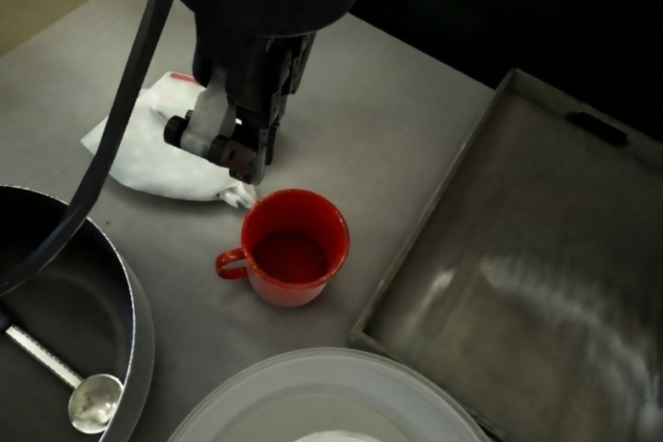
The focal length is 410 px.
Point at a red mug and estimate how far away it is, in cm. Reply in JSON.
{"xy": [275, 241], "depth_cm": 42.5}
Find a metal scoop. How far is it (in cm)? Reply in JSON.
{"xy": [97, 404], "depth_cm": 33.8}
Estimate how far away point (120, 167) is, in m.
0.421
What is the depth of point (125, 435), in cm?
29.0
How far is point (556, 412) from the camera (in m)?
0.373
